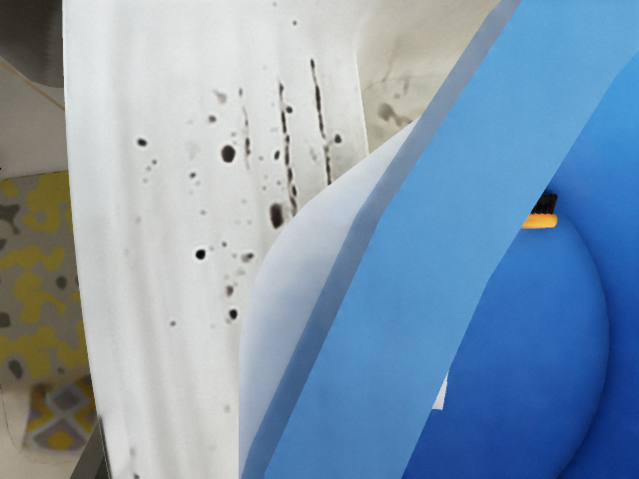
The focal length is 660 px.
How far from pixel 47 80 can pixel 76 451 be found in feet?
1.985

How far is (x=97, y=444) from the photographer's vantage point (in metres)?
0.867

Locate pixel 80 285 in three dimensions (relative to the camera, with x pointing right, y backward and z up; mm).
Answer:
(-116, -319, -22)

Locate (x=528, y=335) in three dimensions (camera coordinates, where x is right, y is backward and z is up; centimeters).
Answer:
(11.3, -35.8, -5.2)

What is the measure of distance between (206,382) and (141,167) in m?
0.118

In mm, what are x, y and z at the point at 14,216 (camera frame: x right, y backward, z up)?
(-497, -1075, 38)

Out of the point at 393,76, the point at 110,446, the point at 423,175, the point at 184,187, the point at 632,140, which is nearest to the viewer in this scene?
the point at 423,175

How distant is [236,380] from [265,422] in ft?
1.021

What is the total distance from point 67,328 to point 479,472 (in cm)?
89.6

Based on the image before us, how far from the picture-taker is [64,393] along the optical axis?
1.097 meters

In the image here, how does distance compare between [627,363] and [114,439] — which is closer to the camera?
[114,439]

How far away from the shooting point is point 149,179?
33.1 cm

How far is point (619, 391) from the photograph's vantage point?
1.181 ft

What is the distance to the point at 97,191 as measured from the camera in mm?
318

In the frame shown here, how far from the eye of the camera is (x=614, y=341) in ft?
1.202

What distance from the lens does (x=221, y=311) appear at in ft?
1.168

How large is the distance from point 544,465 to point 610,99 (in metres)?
0.216

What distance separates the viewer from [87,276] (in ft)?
1.045

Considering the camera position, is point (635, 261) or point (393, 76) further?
point (393, 76)

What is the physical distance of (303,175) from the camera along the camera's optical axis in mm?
397

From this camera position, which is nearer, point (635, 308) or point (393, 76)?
point (635, 308)

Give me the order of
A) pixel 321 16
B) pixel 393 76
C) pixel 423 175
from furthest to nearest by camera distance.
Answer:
pixel 393 76
pixel 321 16
pixel 423 175

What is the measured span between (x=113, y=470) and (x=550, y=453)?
0.232 m
